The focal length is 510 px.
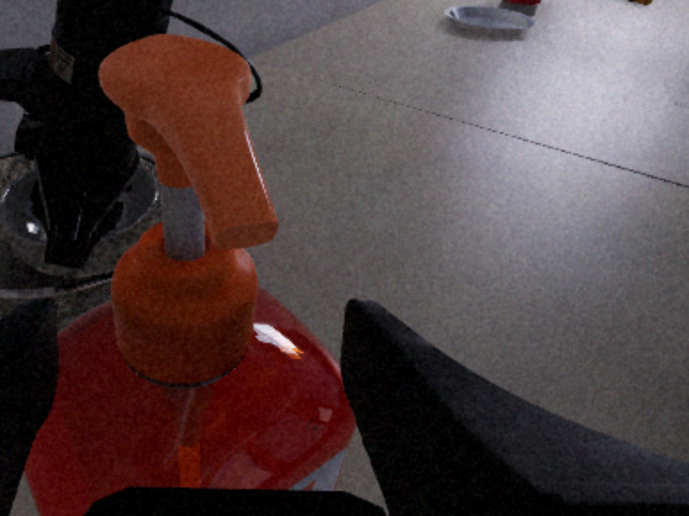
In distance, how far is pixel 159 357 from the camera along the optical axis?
0.367ft

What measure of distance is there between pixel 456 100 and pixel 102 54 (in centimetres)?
71.9

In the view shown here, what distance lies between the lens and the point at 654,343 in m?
0.491

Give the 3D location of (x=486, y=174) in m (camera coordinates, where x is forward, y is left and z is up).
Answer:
(0.671, -0.159, 0.106)

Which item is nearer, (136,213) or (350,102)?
(136,213)

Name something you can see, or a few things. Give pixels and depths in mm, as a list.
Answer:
- shallow oval dish (495, 16): 1283 mm

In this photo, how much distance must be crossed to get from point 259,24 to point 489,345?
717 millimetres

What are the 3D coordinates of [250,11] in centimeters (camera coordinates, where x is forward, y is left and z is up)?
(85.6, 16.9, 43.8)

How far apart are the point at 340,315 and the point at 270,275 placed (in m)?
0.072

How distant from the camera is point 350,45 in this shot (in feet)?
3.376

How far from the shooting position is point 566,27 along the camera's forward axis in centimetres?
128.4

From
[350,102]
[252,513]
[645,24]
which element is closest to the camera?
[252,513]

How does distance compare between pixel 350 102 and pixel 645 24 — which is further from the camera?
pixel 645 24

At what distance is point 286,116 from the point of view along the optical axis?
0.721 metres

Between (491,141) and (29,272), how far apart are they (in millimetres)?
600

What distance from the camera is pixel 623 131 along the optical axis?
84.7 cm

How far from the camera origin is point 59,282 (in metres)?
0.391

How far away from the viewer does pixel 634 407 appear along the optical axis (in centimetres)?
43.4
